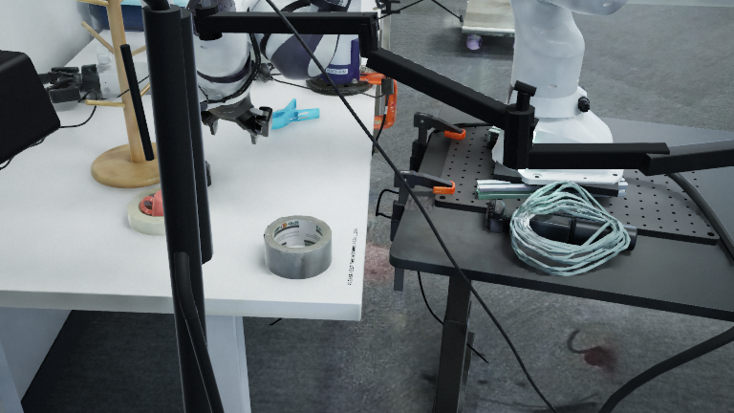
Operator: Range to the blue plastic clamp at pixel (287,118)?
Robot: Approximately 5.0 ft.
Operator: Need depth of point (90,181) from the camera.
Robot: That's 4.3 ft.
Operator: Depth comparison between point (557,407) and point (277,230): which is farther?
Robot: Point (557,407) is farther.
